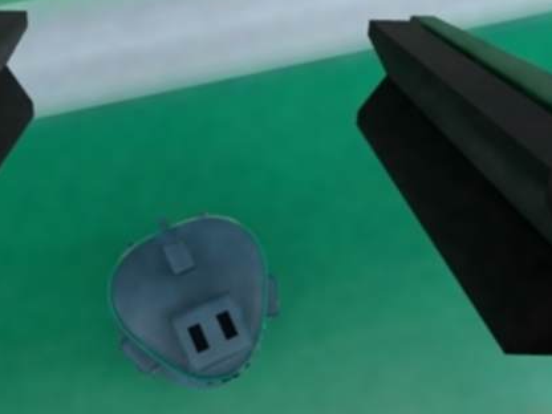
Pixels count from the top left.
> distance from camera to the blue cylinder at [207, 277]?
approx. 15.0 cm
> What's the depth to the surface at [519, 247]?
approx. 7.5 cm
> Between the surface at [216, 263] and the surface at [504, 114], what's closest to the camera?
the surface at [504, 114]
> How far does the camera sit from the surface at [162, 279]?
approx. 14.8 cm
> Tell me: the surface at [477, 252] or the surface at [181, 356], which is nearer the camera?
the surface at [477, 252]
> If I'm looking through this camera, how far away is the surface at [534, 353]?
approx. 7.1 cm
